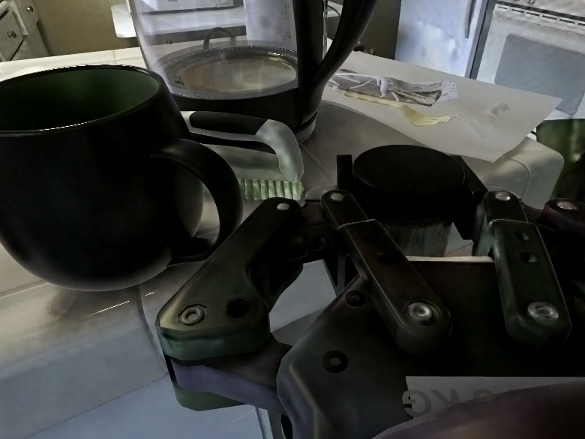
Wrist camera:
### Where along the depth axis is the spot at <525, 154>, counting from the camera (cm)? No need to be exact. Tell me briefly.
The camera is 31 centimeters from the spot at <525, 154>.

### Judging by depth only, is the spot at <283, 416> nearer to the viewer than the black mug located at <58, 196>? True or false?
true

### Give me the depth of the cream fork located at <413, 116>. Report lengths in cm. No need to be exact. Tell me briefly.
That's 37 centimeters.

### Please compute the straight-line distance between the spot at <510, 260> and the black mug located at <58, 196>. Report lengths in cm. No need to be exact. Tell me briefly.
Around 17 centimeters, point to point.

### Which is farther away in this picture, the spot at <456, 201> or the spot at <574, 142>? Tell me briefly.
The spot at <574, 142>, by depth.

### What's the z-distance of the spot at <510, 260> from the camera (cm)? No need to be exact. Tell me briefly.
Estimated at 9 centimeters.

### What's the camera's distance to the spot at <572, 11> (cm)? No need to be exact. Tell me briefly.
It's 139 centimeters away.

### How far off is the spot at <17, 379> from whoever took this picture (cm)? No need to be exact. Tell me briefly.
It's about 21 centimeters away.

